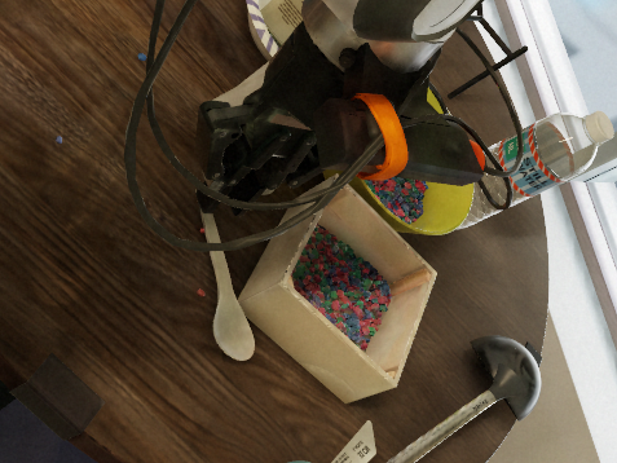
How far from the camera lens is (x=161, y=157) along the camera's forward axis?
72.3cm

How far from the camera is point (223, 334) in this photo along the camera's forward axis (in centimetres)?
69.7

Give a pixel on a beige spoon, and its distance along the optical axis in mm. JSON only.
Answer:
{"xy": [227, 329], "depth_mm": 702}

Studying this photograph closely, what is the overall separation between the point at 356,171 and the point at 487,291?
45.8 cm

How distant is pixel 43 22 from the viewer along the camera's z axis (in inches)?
27.39

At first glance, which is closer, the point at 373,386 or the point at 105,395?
the point at 105,395

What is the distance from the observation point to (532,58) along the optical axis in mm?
1571

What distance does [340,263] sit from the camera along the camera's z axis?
2.622ft

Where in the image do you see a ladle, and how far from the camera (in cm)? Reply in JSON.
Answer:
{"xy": [521, 386], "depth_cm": 80.9}

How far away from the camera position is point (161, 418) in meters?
0.64

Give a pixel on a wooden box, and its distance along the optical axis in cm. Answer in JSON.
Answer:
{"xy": [380, 245], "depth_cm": 79.5}

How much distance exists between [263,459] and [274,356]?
85mm

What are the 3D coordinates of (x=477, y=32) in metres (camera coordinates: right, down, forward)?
(0.213, -0.249, 1.127)

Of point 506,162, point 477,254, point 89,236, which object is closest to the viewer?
point 89,236

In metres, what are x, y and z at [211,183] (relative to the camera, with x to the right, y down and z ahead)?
(-0.072, -0.036, 0.666)

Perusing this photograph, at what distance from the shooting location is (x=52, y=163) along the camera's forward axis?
2.150ft

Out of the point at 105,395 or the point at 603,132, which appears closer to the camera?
the point at 105,395

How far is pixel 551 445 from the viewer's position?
1.36m

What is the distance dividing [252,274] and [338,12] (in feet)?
1.02

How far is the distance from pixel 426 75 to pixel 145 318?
0.27 m
